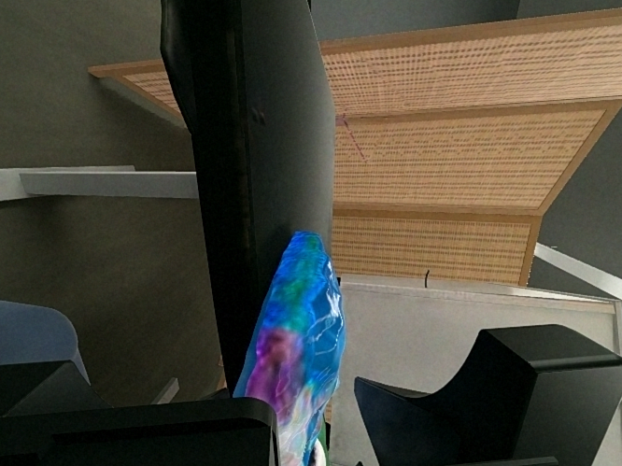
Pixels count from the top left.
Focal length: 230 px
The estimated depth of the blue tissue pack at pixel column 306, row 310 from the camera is 111 millimeters.
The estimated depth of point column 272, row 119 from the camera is 134 millimeters.
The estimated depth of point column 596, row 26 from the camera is 505 millimeters.
